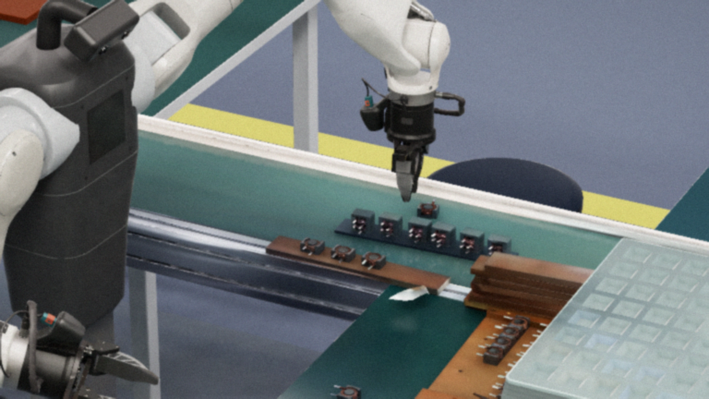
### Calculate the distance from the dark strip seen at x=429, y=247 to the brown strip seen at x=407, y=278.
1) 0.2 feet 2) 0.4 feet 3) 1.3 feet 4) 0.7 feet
2

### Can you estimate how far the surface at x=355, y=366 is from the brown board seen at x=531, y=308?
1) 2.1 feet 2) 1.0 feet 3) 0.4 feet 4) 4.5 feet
2

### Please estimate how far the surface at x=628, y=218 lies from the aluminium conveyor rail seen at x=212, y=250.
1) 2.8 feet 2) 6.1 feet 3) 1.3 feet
2

